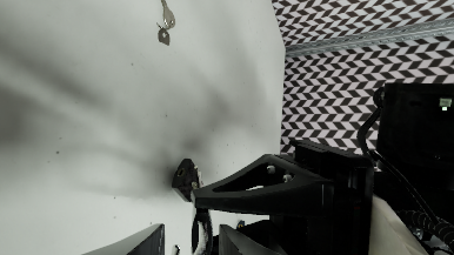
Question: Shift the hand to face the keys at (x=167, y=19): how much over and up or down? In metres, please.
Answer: Left by 0.025m, up by 0.131m.

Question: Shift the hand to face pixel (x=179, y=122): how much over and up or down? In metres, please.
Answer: Left by 0.015m, up by 0.034m.

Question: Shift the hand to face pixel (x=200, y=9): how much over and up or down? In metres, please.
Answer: Right by 0.007m, up by 0.163m.

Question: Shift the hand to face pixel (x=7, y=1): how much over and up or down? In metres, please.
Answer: Left by 0.088m, up by 0.104m.

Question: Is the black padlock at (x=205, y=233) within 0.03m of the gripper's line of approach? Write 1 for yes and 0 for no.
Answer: 1

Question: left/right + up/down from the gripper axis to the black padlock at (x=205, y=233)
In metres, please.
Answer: Right by 0.007m, down by 0.014m.

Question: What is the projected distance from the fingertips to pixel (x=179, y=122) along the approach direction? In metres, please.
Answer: Roughly 0.135m.

